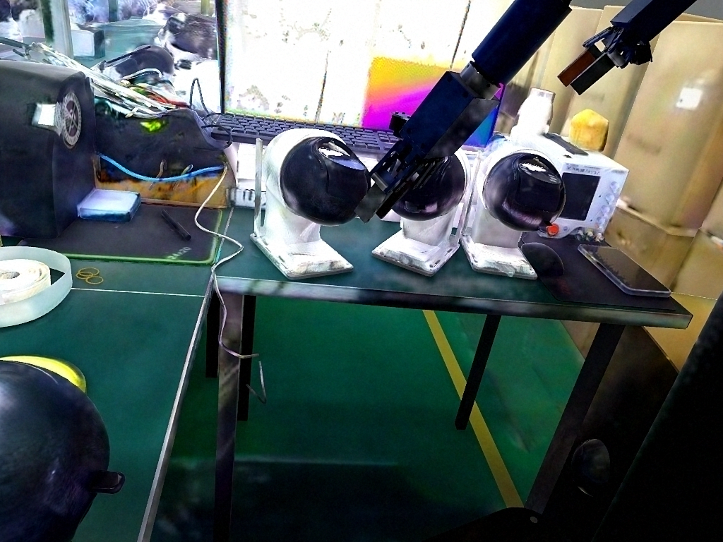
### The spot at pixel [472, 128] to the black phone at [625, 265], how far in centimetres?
46.5 centimeters

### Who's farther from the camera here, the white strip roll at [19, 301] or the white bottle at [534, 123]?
the white bottle

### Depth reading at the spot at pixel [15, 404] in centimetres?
22.7 centimeters

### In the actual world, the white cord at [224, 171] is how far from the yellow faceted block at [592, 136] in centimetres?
68.8 centimeters

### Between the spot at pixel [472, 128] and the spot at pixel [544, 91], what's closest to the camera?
the spot at pixel [472, 128]

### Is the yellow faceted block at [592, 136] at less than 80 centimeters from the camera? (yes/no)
no

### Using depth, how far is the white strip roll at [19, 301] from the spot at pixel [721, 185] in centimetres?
166.8 centimeters

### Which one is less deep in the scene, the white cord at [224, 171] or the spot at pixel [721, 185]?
the white cord at [224, 171]

